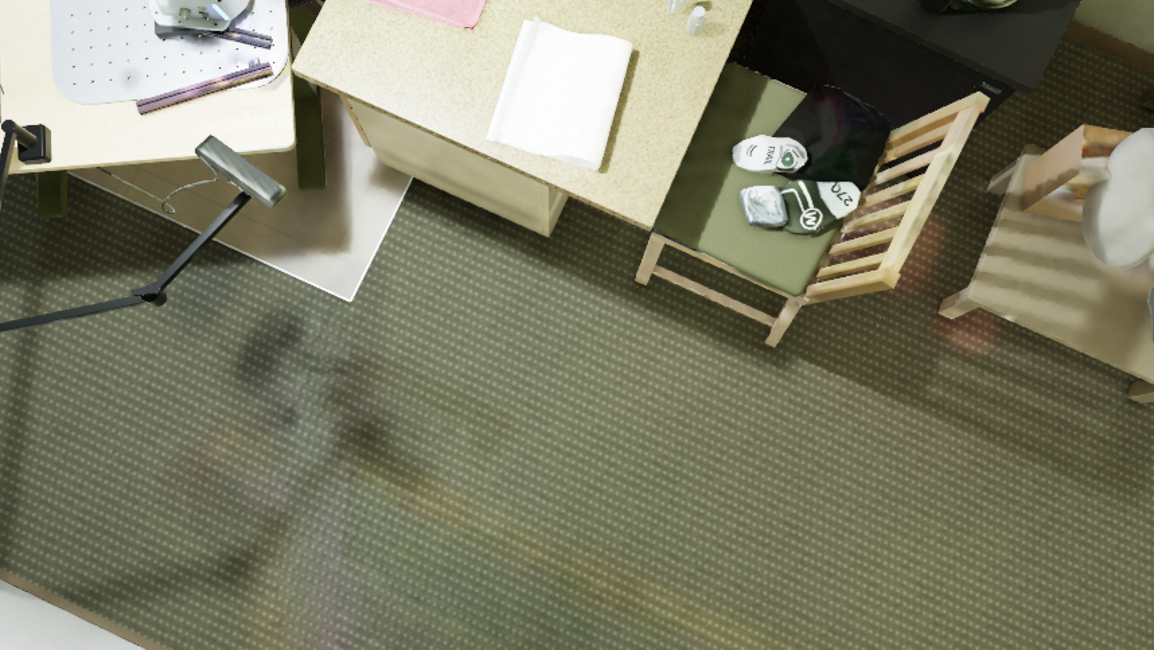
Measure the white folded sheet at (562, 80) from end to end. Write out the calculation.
Physical size ≈ 27.9 cm
Endpoints: (542, 154), (576, 33)
Size in pixels = √((576 − 542)² + (154 − 33)²) = 126 px
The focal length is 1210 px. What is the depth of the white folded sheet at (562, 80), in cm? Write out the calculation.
Distance = focal length × physical size ÷ size in pixels = 1210 × 27.9 ÷ 126 = 267.9 cm
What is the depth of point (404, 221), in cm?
341.2
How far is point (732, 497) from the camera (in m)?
3.283
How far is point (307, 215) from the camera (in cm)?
340.9
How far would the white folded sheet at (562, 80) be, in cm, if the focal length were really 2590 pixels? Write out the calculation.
Distance = focal length × physical size ÷ size in pixels = 2590 × 27.9 ÷ 126 = 573.5 cm
